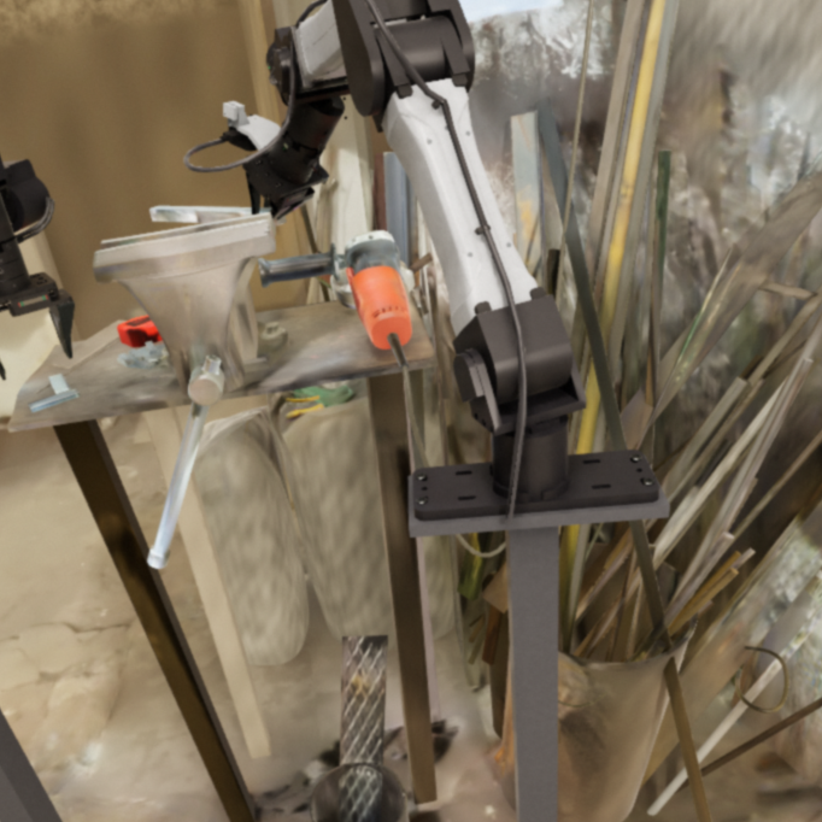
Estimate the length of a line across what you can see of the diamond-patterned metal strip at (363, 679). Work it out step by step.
True span ≈ 21.9 cm
Edges: (360, 762), (365, 635)
Apparent span = √((365 - 360)² + (762 - 635)²) = 127 px
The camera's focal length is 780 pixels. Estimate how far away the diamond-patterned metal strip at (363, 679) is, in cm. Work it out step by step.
Distance from the camera = focal length · true span / apparent span = 780 · 21.9 / 127 = 134.5 cm
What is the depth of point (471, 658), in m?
1.549
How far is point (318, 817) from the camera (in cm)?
130.0
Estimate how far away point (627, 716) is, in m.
1.199
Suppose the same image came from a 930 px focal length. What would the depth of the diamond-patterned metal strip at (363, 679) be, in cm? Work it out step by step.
Distance from the camera = focal length · true span / apparent span = 930 · 21.9 / 127 = 160.4 cm
